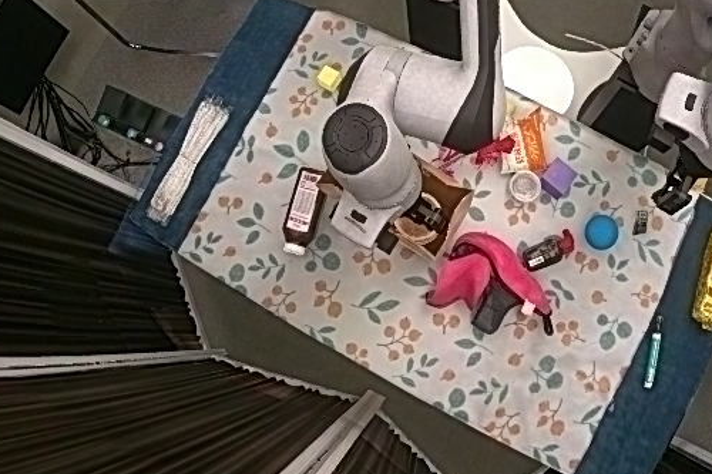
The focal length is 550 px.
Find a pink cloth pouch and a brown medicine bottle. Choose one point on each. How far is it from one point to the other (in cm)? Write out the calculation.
Pink cloth pouch: pixel (472, 271), depth ≈ 87.2 cm
Brown medicine bottle: pixel (294, 224), depth ≈ 100.6 cm
Gap across the image ≈ 30.5 cm
Depth gap = 100.6 − 87.2 = 13.4 cm
Straight-line distance = √(gap across the image² + depth gap²) = √(30.5² + 13.4²) = 33.3 cm
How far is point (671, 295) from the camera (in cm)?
88.2
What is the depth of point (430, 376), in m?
0.942
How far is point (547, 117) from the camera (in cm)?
99.6
